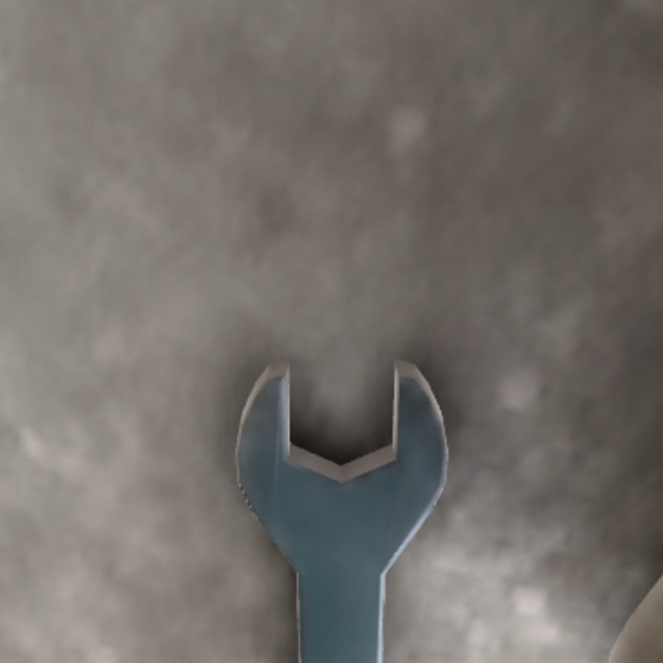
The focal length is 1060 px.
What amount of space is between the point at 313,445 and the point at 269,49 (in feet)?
0.101

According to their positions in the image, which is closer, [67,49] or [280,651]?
[67,49]

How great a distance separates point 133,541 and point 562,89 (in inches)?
1.93

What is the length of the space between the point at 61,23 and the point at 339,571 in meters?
0.046

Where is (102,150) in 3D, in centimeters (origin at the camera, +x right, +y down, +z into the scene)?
(-1.6, -1.3, 7.4)

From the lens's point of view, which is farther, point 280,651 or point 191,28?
point 280,651

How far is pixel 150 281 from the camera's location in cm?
7.8

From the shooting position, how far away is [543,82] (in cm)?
7.3

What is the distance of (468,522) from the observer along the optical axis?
8.7cm

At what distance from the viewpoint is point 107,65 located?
0.072m

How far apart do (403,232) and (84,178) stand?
0.023 metres

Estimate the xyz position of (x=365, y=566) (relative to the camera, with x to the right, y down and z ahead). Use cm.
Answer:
(0.3, 1.9, 8.4)

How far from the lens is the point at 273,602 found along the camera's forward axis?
90mm

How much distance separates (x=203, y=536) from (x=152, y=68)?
3.8 cm

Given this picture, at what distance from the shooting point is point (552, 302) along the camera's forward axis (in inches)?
3.11

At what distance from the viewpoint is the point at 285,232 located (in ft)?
0.252

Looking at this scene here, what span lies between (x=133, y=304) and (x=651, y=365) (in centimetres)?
3.9

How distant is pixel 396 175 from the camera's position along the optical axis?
0.246 ft

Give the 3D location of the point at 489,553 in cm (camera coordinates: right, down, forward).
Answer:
(1.3, 1.8, 8.8)

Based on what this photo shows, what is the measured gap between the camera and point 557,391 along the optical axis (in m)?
0.082
